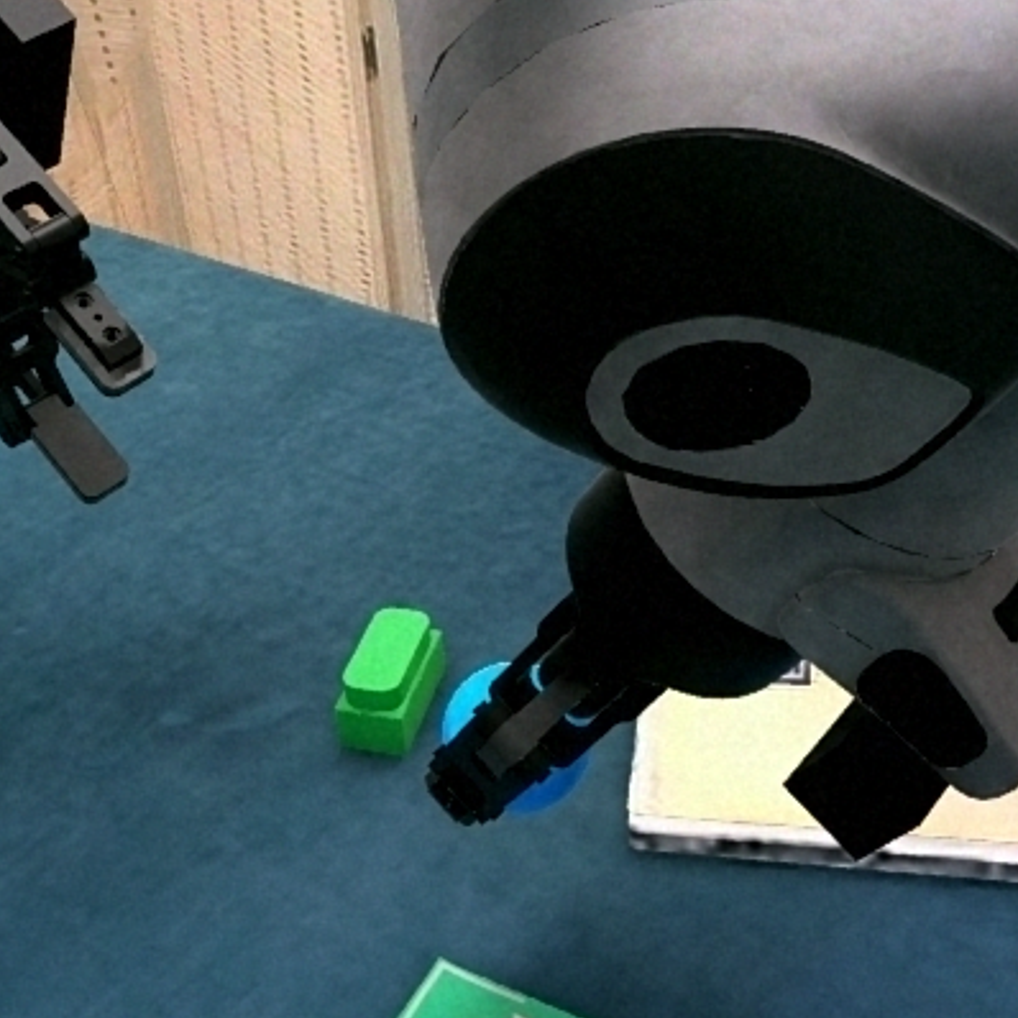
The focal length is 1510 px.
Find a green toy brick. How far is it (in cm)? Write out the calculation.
Location: (374, 684)
Endpoints: (359, 748), (421, 611)
Span in pixels = √((421 − 359)² + (748 − 611)²) = 150 px
True span ≈ 7.1 cm
Depth = focal length × true span ÷ span in pixels = 1510 × 7.1 ÷ 150 = 71.5 cm
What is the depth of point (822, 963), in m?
0.561
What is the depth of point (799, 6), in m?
0.255
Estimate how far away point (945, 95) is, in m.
0.249
